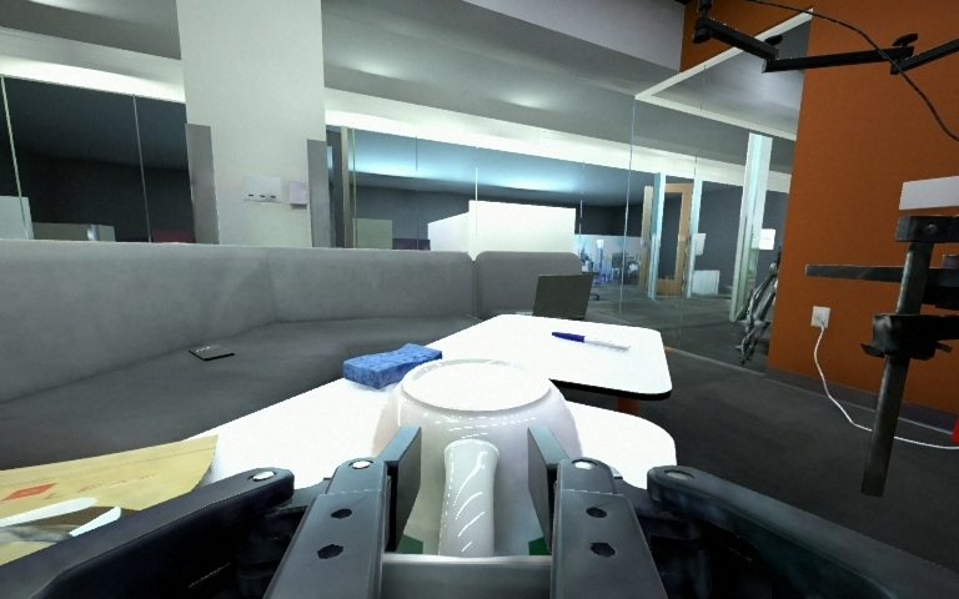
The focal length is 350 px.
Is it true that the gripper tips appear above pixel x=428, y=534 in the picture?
Yep.
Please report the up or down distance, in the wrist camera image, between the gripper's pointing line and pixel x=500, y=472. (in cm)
1.0 down
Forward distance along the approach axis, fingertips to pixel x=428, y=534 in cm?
1.0
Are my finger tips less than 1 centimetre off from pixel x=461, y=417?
Nope.
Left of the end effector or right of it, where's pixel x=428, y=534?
left
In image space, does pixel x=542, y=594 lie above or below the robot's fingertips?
Below.
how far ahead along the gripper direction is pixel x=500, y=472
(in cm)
1.1
